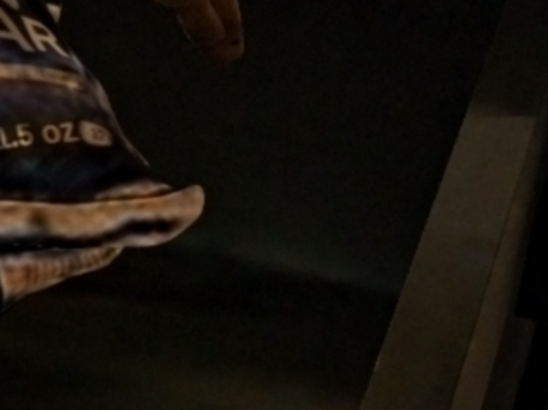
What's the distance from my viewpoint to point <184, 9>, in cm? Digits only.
61.3
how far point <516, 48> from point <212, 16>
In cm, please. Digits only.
9.0
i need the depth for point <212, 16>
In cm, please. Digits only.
61.9
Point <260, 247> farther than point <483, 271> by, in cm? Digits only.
16.7
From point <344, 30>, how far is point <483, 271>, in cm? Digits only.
31.2
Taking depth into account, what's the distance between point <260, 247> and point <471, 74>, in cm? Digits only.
15.0
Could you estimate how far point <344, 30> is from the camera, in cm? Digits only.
84.1
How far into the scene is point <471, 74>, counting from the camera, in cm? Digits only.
82.2
